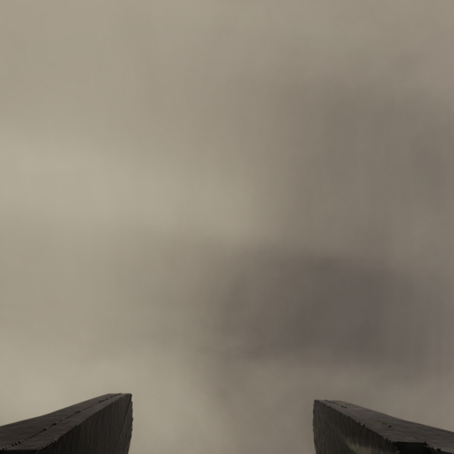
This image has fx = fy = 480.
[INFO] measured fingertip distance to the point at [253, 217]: 7.2 cm
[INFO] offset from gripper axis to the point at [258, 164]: right: 1.2 cm, then up: 2.9 cm
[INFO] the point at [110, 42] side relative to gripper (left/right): left
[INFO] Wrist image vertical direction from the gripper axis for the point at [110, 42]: up
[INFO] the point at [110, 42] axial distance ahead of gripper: 9.8 cm
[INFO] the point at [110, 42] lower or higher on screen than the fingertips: higher
